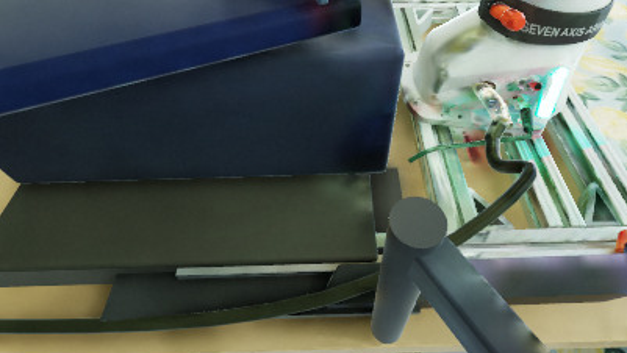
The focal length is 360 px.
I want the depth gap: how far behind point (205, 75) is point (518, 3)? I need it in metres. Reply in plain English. Close to 0.063 meters.
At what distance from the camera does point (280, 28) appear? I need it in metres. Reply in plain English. About 0.258 meters.
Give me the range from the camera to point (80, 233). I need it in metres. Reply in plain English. Somewhere near 0.388 meters.
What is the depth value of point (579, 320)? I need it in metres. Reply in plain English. The camera is 0.342 meters from point (579, 320).
